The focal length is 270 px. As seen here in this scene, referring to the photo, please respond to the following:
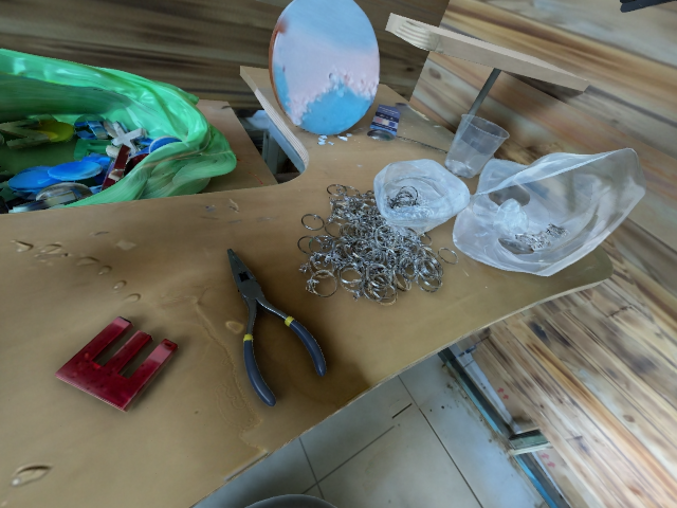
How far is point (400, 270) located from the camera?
261 mm

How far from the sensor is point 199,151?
12.79 inches

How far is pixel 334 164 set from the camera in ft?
1.261

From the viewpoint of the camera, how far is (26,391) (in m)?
0.142

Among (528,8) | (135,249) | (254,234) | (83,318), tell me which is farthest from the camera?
(528,8)

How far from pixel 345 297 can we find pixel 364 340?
0.040 metres

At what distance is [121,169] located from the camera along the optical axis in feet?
0.912

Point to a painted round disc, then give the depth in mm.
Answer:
[328,49], 374 mm

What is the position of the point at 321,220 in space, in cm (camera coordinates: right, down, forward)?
(-1.9, -3.6, 29.6)

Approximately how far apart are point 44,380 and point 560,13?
911 millimetres

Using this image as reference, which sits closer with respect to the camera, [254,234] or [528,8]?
[254,234]

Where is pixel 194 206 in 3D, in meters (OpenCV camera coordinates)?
(-0.138, -0.045, 0.260)

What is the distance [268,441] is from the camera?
0.509 ft

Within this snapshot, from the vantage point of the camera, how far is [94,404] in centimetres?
14.6

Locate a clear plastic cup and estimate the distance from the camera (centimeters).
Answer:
[470,151], 43.9 centimeters

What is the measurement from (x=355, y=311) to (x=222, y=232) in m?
0.140

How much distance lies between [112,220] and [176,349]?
0.440ft

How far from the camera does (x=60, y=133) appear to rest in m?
0.353

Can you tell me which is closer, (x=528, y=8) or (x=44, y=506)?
(x=44, y=506)
